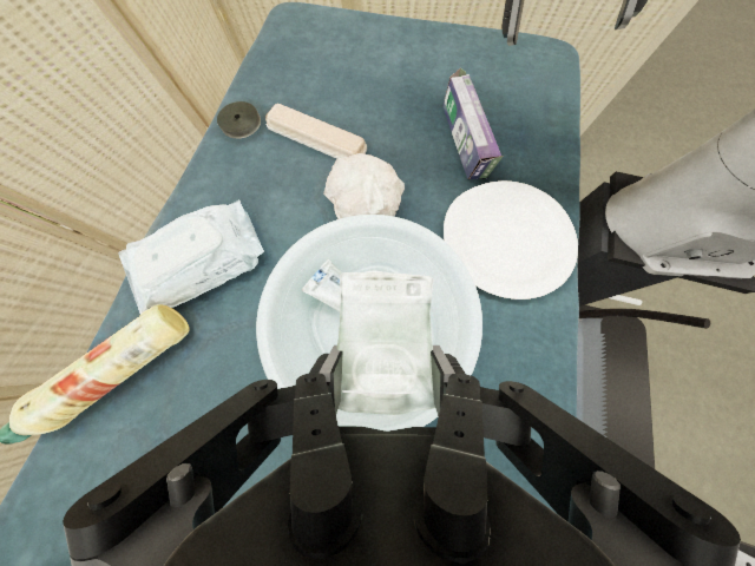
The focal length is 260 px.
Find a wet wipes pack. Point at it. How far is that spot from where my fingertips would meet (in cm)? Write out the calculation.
Where the fingertips would meet: at (386, 364), depth ≈ 14.7 cm
Wet wipes pack: at (202, 251), depth ≈ 35.7 cm
Forward = object depth − fingertip depth = 35.7 − 14.7 = 21.0 cm
Right of the fingertips ≈ -24.6 cm
Down from the fingertips ≈ -8.9 cm
Total distance = √(forward² + right² + down²) = √(21.0² + (-24.6)² + (-8.9)²) = 33.5 cm
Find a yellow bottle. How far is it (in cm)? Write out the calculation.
Position in the image: (161, 326)
Edge pixels: (84, 354), (109, 391)
Apparent span = √((109 − 84)² + (391 − 354)²) = 45 px
True span ≈ 5.6 cm
Depth = focal length × true span ÷ apparent span = 260 × 5.6 ÷ 45 = 32.4 cm
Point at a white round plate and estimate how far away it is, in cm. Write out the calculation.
Position in the image: (493, 219)
Edge pixels: (477, 186), (550, 291)
Apparent span = √((550 − 477)² + (291 − 186)²) = 128 px
True span ≈ 20.5 cm
Depth = focal length × true span ÷ apparent span = 260 × 20.5 ÷ 128 = 41.6 cm
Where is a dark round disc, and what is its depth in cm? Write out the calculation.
Position in the image: (238, 124)
Edge pixels: (220, 129), (257, 111)
Apparent span = √((257 − 220)² + (129 − 111)²) = 41 px
True span ≈ 7.7 cm
Depth = focal length × true span ÷ apparent span = 260 × 7.7 ÷ 41 = 48.8 cm
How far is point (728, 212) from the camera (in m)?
0.316
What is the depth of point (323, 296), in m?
0.342
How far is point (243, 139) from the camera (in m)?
0.504
